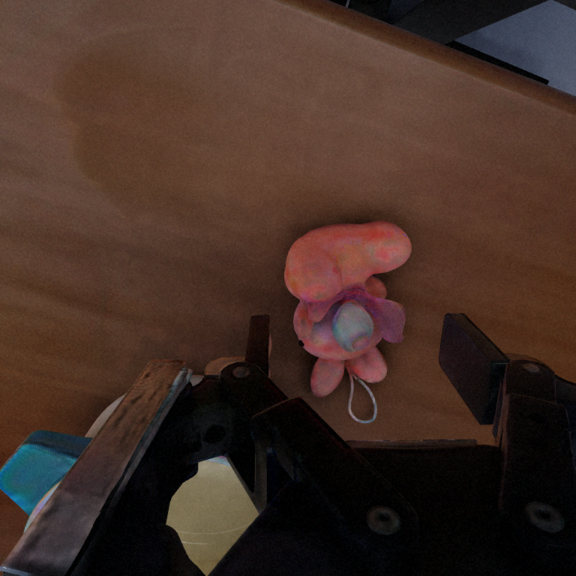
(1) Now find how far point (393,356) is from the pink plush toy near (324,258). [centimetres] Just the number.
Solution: 8.1
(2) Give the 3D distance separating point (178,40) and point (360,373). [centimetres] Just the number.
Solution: 15.7
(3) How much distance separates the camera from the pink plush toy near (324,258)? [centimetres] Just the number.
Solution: 16.0
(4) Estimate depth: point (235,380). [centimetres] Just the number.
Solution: 11.3
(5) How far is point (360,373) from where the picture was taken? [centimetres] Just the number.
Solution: 20.8
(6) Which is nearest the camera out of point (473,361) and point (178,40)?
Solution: point (473,361)
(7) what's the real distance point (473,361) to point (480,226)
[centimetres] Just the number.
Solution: 7.8
